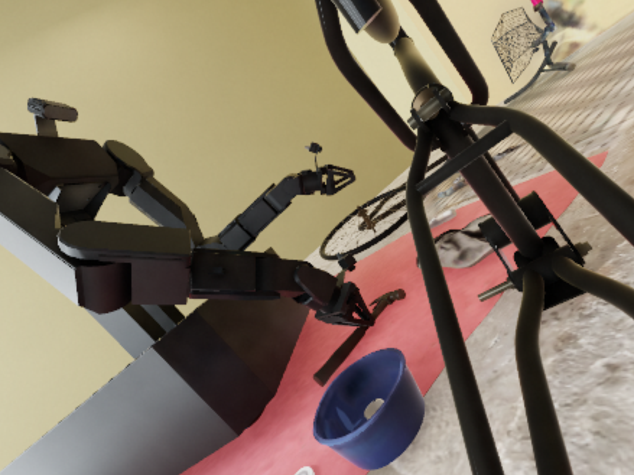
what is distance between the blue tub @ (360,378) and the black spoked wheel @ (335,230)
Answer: 134 centimetres
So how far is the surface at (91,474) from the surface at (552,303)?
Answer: 82 centimetres
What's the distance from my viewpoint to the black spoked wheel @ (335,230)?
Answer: 179 centimetres
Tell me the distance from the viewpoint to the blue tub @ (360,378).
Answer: 46 centimetres
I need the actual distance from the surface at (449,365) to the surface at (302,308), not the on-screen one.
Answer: 77 centimetres
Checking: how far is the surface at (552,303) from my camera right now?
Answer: 37 centimetres
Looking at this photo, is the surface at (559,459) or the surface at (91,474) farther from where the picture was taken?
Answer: the surface at (91,474)
